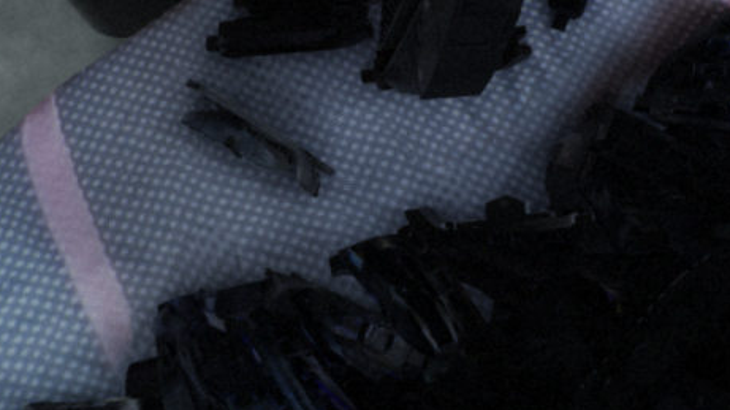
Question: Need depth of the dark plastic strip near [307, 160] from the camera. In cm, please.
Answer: 34.1 cm

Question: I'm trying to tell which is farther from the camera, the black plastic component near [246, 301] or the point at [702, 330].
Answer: the black plastic component near [246, 301]

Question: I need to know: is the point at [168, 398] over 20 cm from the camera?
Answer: yes

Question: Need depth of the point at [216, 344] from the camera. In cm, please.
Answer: 32.2 cm

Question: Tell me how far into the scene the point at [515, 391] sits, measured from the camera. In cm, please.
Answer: 29.5 cm

